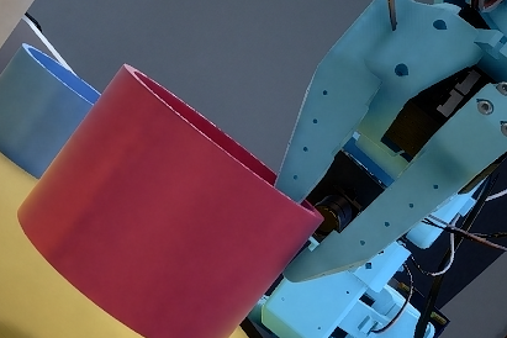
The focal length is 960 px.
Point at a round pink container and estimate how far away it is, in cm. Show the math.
Position in the image: (185, 275)
Edges: (64, 144), (261, 297)
Apparent span = √((261 − 64)² + (297 − 144)²) = 249 px
Physical span ≈ 7.6 cm
Distance = focal length × physical span / apparent span = 960 × 7.6 / 249 = 29.3 cm
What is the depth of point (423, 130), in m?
0.315
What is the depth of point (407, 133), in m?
0.323
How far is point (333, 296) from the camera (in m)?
0.529
